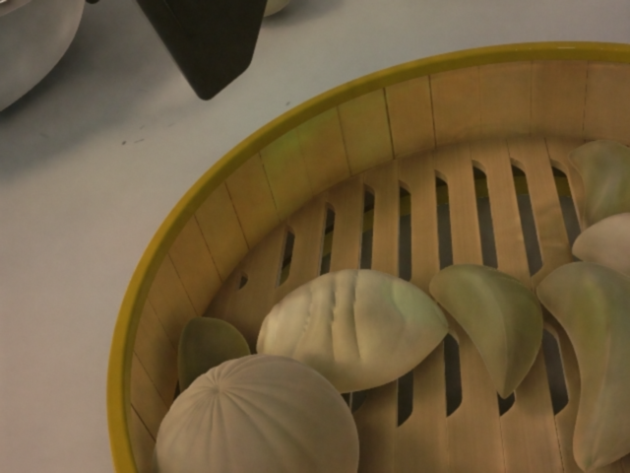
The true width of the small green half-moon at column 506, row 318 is 2.2cm.
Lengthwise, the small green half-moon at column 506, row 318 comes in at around 3.6cm.
